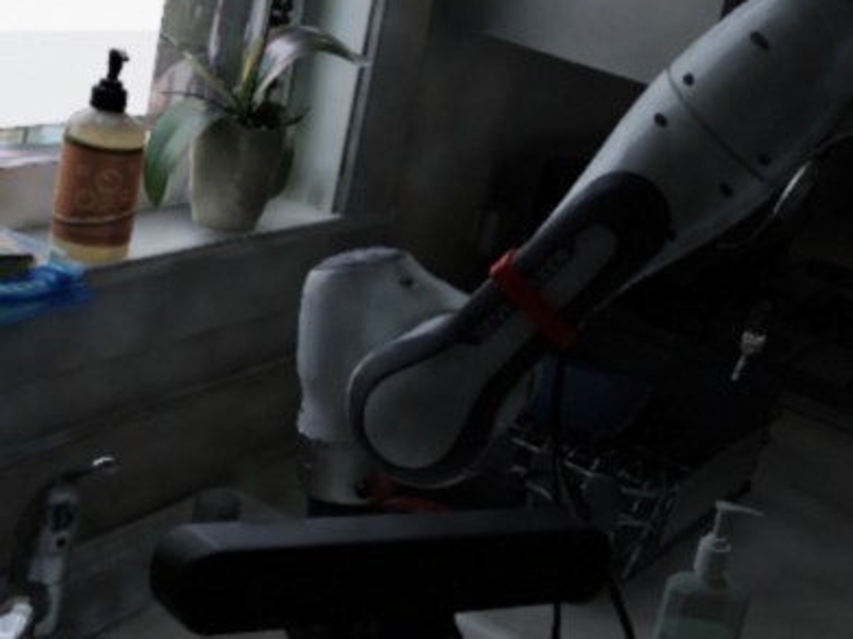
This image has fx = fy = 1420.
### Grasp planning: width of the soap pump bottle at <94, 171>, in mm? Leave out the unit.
66

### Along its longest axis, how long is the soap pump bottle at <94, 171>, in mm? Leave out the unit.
127

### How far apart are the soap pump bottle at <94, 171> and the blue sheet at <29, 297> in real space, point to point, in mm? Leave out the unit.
124

